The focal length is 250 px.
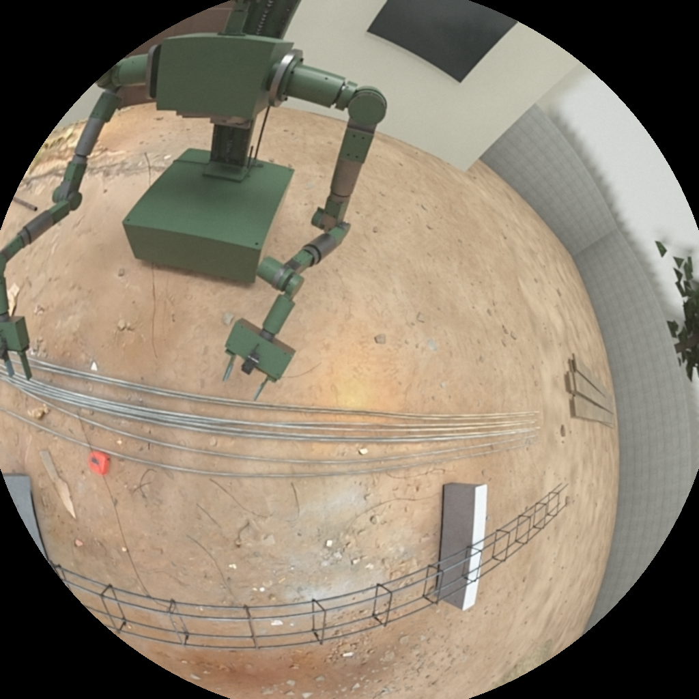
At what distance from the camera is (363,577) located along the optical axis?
689mm

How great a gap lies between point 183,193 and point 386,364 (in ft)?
3.352

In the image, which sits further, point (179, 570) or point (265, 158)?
point (265, 158)

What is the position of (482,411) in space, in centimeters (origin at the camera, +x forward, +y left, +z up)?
(120.1, -71.1, -33.3)

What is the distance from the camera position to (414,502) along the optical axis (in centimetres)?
88.0

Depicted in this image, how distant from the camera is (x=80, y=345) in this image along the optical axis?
537mm

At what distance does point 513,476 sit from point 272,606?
141.7 cm

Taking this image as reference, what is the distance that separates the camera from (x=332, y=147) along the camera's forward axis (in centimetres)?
150.7

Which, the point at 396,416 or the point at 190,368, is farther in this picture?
the point at 396,416

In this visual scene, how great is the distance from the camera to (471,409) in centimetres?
116.7

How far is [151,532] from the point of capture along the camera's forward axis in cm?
47.4

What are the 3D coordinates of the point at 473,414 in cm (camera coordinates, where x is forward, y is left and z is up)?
(116.5, -63.2, -32.9)

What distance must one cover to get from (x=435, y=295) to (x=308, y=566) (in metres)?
1.386

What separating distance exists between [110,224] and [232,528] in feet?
4.394

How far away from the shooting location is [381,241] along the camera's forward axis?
4.228 ft

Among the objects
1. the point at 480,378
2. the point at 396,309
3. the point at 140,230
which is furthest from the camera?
the point at 480,378

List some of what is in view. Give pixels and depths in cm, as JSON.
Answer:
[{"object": "long rectangular block", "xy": [463, 506], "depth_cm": 81.6}, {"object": "loose rebar bar", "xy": [76, 404], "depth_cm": 47.5}, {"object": "grey rebar cage", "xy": [339, 607], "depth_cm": 41.9}]

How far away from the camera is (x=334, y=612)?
59.1 centimetres
